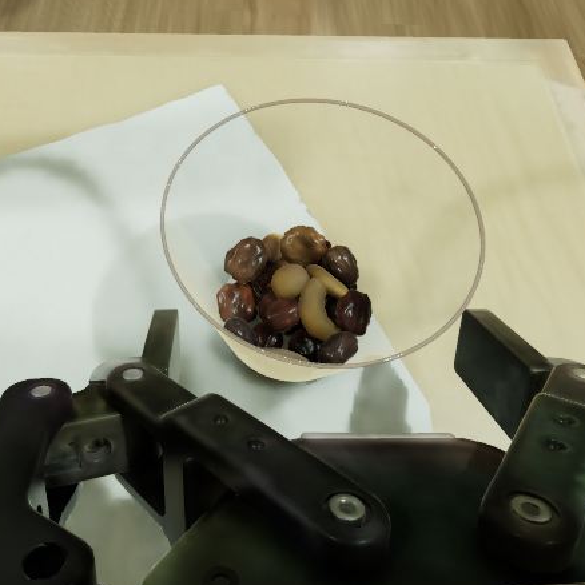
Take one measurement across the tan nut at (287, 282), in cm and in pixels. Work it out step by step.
Actual size: about 1.4 cm
Opposite edges: (275, 295), (303, 267)
Size in pixels = sqrt((303 - 275)^2 + (295 - 267)^2) = 40 px
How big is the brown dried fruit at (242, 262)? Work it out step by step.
Actual size: about 1.8 cm
Opposite edges: (231, 276), (262, 240)
Size in pixels = sqrt((262 - 231)^2 + (276 - 240)^2) = 48 px
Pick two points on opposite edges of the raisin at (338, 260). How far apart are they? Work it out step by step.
Actual size: about 1.6 cm
Opposite edges: (326, 250), (359, 277)
Size in pixels = sqrt((359 - 326)^2 + (277 - 250)^2) = 43 px
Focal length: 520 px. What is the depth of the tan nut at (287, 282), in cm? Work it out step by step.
Depth = focal length * actual size / size in pixels = 520 * 1.4 / 40 = 18.2 cm
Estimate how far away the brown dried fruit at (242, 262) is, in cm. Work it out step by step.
Depth = focal length * actual size / size in pixels = 520 * 1.8 / 48 = 19.5 cm
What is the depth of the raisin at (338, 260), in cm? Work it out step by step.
Depth = focal length * actual size / size in pixels = 520 * 1.6 / 43 = 19.3 cm
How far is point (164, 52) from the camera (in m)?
0.276
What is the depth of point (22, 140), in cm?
24.7
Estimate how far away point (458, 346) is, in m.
0.159
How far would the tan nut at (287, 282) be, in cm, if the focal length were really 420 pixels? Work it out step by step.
Depth = focal length * actual size / size in pixels = 420 * 1.4 / 40 = 14.7 cm
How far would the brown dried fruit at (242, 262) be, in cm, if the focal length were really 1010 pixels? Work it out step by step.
Depth = focal length * actual size / size in pixels = 1010 * 1.8 / 48 = 37.9 cm
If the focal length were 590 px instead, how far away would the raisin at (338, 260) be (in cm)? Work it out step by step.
Depth = focal length * actual size / size in pixels = 590 * 1.6 / 43 = 22.0 cm
